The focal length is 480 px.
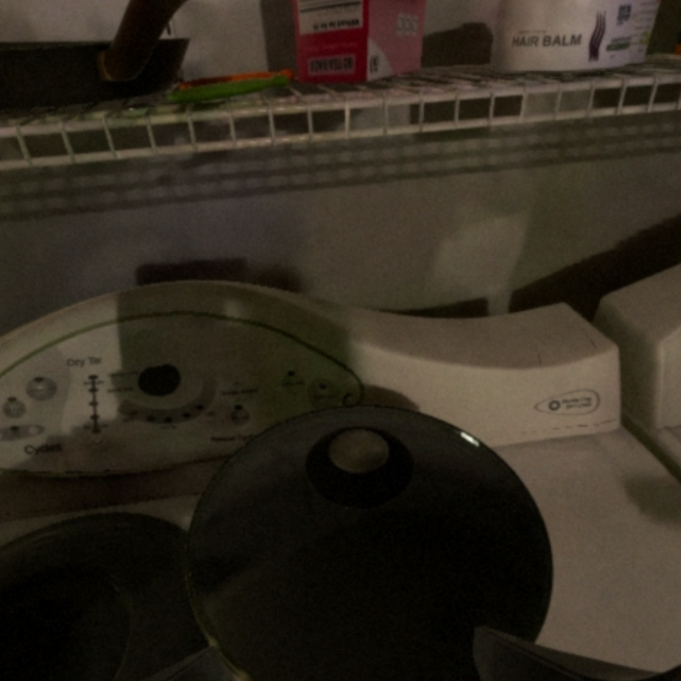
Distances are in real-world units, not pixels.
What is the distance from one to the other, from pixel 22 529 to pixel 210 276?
39.7cm

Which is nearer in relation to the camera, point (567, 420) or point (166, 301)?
point (166, 301)

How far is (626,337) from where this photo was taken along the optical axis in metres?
0.514

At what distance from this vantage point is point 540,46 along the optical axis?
1.178 feet

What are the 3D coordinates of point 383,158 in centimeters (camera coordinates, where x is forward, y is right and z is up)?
(66.2, 5.9, 25.0)

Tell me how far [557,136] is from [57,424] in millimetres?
727

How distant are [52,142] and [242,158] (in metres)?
0.223

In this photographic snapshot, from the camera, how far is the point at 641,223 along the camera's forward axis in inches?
31.54

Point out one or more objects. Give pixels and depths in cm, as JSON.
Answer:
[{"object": "black frying pan", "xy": [130, 48], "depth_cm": 27.5}, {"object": "green-handled utensil", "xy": [232, 91], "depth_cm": 33.2}]

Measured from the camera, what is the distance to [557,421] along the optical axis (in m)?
0.469

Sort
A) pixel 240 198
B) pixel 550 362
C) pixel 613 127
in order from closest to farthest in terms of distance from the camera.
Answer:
pixel 550 362 < pixel 240 198 < pixel 613 127

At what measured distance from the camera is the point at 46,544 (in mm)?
367

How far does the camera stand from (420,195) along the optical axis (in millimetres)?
700

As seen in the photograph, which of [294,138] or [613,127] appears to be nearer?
[294,138]

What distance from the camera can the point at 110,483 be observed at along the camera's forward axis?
0.417 m

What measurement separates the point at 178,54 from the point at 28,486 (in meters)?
0.377

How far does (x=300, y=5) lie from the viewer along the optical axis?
0.380 m

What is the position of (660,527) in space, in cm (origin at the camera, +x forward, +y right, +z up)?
(38.9, 25.8, -15.1)
